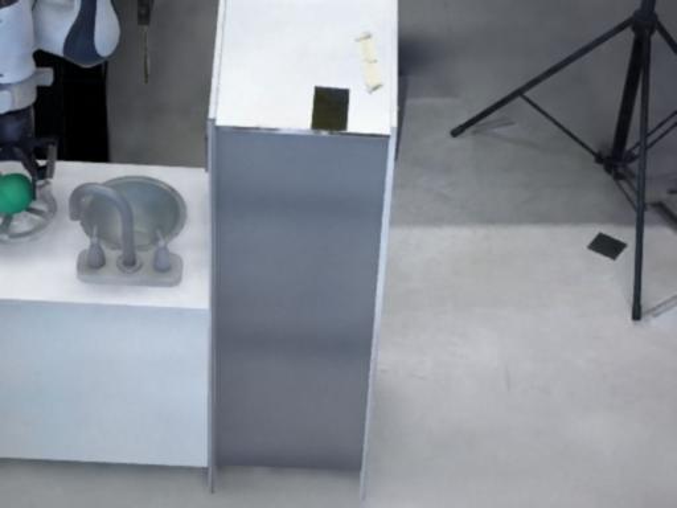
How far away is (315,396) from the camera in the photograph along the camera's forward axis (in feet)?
10.936

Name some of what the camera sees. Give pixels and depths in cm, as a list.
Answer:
- tap knob (97,261): 319.0 cm
- grey tap spout (97,191): 310.9 cm

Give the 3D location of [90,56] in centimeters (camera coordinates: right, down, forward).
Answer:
(-36.0, -28.7, 310.1)

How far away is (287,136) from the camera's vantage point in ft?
9.648

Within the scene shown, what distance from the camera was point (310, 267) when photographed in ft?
10.257

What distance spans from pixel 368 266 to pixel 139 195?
0.448 m

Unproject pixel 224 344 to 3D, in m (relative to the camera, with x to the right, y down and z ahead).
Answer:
(-0.174, 0.138, 3.251)

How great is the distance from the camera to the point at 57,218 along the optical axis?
329.2 cm

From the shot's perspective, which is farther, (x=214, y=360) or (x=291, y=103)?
(x=214, y=360)

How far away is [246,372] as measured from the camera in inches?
129.77

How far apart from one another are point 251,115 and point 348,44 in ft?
0.673

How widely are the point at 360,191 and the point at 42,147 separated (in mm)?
512

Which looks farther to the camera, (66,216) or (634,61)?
(634,61)

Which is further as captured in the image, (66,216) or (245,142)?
(66,216)

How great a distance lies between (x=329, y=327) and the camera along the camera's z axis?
10.558 feet

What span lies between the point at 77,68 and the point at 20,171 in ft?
0.925

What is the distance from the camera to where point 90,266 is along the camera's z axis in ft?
10.495

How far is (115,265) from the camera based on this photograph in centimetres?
320.7
